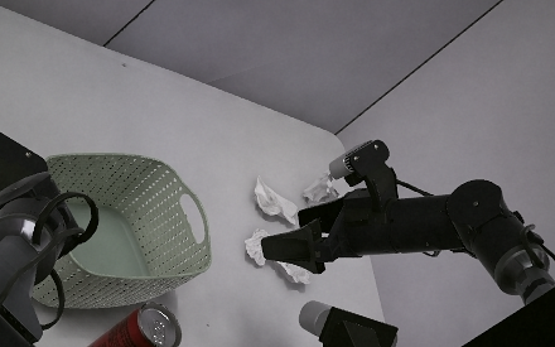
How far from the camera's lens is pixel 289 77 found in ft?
7.499

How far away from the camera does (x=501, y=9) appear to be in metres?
2.235

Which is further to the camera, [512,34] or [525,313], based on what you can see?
[512,34]

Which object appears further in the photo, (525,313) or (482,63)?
(482,63)

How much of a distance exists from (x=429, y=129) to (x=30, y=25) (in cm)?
54.1

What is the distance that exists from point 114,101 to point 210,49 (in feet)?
0.524

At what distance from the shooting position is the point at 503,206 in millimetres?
1774

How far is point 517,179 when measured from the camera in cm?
213.5

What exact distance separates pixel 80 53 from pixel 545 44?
22.39 inches

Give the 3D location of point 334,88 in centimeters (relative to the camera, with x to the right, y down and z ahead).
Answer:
(7.6, -11.2, 232.8)

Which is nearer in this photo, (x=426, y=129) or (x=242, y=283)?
(x=242, y=283)

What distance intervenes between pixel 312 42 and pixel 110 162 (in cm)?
42.0

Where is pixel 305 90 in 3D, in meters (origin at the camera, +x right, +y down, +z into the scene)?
(0.037, -0.110, 2.317)

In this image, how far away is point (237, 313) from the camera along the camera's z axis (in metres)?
2.056

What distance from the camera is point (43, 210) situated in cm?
128.5

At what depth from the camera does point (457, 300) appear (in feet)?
7.083

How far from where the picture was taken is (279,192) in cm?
224.0

